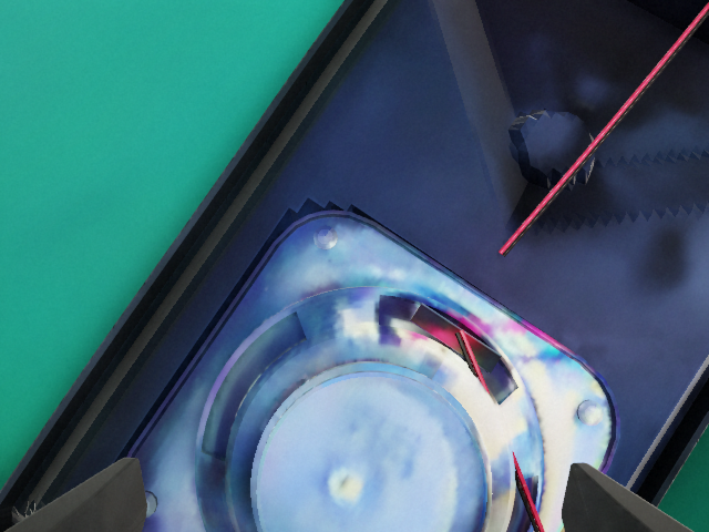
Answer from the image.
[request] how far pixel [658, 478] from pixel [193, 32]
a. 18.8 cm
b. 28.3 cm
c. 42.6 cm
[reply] a
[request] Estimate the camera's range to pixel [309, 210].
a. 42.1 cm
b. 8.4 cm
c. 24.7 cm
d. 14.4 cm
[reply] d
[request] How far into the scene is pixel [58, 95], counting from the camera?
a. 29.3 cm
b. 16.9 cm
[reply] b
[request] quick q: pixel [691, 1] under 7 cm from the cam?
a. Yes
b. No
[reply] b
